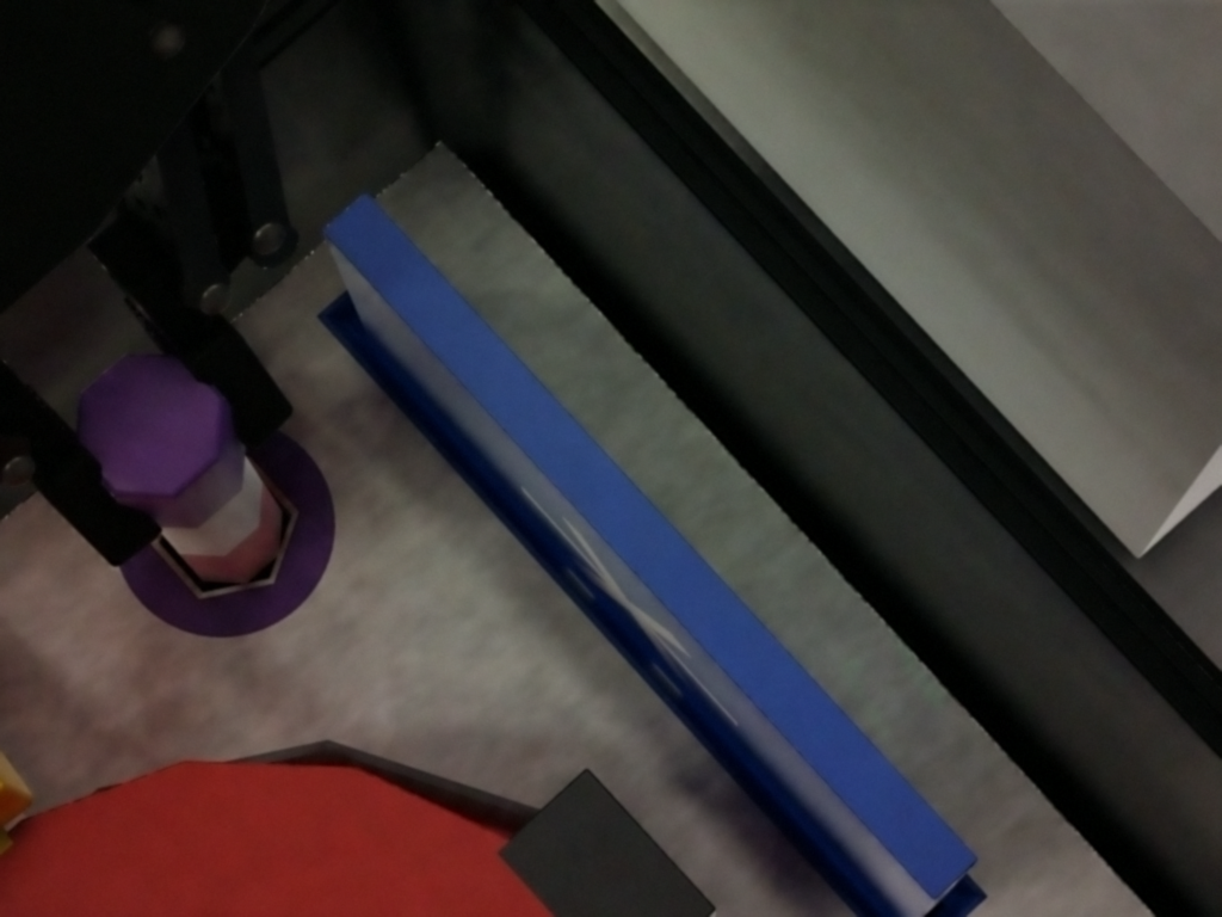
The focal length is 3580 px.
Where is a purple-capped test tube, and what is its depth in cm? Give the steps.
Position in the image: (189, 469)
Edges: (138, 509), (233, 426)
Size in the image = sqrt((233 - 138)^2 + (509 - 426)^2) = 126 px
True size ≈ 1.6 cm
Distance = focal length * true size / size in the image = 3580 * 1.6 / 126 = 45.5 cm
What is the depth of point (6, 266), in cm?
42.4
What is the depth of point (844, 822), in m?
0.481
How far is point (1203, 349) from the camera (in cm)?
44.7
